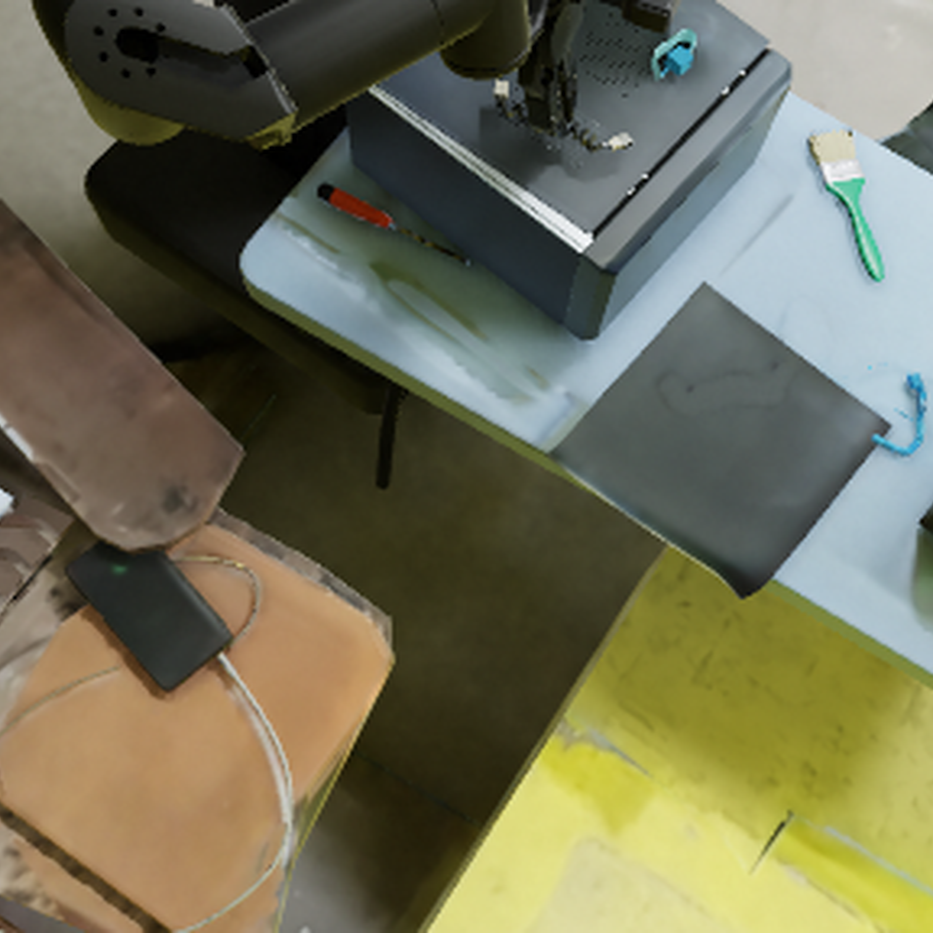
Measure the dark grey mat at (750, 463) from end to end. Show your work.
Actual span ≈ 27.3 cm
Opposite edges: (625, 368), (820, 517)
Span in pixels = √((820 − 625)² + (517 − 368)²) = 245 px
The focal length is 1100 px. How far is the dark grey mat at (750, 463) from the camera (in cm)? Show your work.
Depth = focal length × actual span / span in pixels = 1100 × 27.3 / 245 = 122.6 cm
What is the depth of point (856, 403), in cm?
126.2
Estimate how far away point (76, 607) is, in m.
1.090
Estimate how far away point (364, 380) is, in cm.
167.9
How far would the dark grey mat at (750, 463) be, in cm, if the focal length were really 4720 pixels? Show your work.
Depth = focal length × actual span / span in pixels = 4720 × 27.3 / 245 = 525.9 cm
